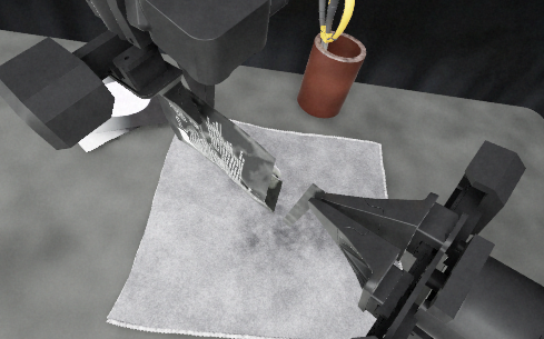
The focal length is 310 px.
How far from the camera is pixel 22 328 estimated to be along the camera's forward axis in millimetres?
285

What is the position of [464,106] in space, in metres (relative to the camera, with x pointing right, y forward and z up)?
(0.390, 0.640, 0.128)

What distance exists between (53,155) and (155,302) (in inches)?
9.44

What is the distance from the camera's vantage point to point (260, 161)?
24.0cm

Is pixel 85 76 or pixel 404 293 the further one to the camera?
pixel 404 293

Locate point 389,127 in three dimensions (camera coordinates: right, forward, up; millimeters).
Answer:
(208, 557, 75)

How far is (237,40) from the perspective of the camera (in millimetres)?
141

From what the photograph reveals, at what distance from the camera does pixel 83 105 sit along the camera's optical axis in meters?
0.155

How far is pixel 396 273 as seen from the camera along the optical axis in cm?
17.9

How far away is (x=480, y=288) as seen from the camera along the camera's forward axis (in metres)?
0.157

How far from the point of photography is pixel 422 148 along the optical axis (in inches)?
21.15

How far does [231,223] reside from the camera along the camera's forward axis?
384mm

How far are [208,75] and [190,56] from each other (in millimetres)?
12

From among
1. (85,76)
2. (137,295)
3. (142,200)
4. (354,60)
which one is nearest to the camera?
(85,76)

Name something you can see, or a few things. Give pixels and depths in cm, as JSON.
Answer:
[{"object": "brown cup", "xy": [339, 73], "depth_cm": 46.5}, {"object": "yellow handled scissors", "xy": [333, 1], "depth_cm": 40.9}]

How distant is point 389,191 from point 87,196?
0.406 metres

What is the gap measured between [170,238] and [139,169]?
0.365ft

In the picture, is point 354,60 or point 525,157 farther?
point 525,157
